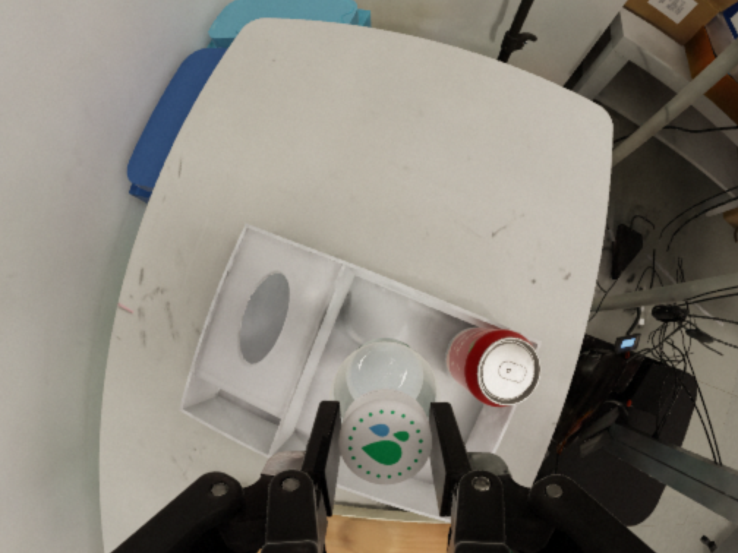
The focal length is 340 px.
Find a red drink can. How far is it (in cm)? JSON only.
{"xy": [508, 366], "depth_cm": 25.6}
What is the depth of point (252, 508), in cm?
7.4
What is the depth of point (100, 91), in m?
0.309
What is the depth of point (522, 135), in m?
0.381
